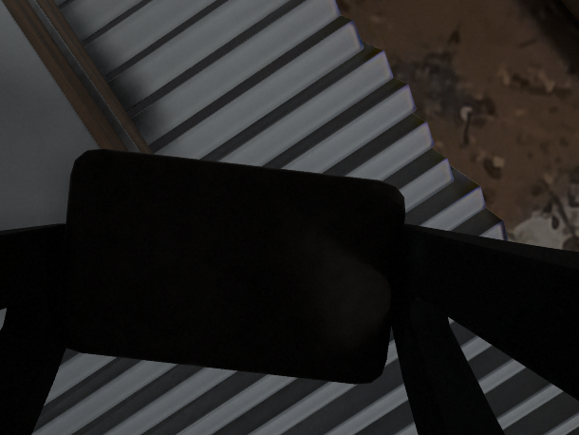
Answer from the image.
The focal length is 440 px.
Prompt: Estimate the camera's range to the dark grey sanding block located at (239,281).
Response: around 70 millimeters

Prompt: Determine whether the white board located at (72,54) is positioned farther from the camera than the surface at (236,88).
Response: no

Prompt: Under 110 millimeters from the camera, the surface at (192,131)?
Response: no

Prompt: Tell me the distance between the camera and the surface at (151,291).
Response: around 69 millimeters

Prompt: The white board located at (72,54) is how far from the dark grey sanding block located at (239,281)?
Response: around 116 millimeters

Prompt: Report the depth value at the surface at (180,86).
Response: around 173 millimeters

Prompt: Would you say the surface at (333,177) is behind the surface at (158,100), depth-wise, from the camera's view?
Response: no

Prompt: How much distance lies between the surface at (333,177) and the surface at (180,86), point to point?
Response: around 123 millimeters

